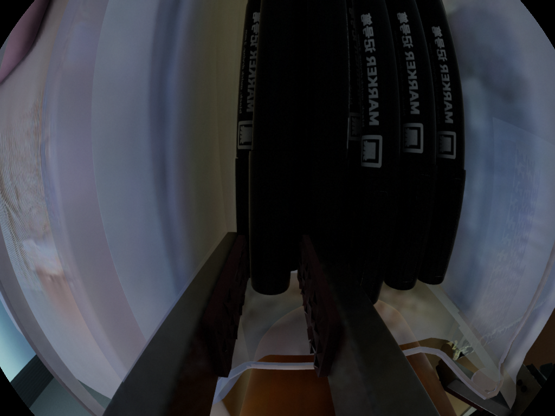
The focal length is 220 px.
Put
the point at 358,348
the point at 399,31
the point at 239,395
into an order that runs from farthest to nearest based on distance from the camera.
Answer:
the point at 239,395 > the point at 399,31 > the point at 358,348

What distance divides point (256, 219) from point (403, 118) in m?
0.06

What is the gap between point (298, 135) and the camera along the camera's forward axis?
70mm

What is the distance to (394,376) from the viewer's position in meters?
0.02

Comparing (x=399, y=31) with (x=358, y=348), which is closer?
(x=358, y=348)

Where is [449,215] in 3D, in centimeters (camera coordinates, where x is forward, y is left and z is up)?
(6.1, -6.0, -0.3)

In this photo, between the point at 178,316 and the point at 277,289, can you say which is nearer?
the point at 178,316

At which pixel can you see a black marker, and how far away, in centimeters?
(278,129), 5.8 centimeters

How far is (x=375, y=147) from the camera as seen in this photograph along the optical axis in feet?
0.20

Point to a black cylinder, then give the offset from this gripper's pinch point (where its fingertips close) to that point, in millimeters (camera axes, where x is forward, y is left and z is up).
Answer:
(267,189), offset (-9, 2, 21)

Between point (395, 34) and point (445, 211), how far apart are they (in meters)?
0.07

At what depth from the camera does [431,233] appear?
0.225ft

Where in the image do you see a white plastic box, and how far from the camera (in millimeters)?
(150, 93), 23 millimeters

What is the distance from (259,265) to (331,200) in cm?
3.0

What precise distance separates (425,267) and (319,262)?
0.05m

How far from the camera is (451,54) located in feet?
0.17

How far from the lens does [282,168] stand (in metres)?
0.06

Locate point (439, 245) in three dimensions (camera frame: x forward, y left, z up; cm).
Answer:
(6.6, -6.0, -1.4)

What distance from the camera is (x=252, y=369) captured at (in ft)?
0.27

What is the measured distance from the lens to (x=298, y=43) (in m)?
0.06
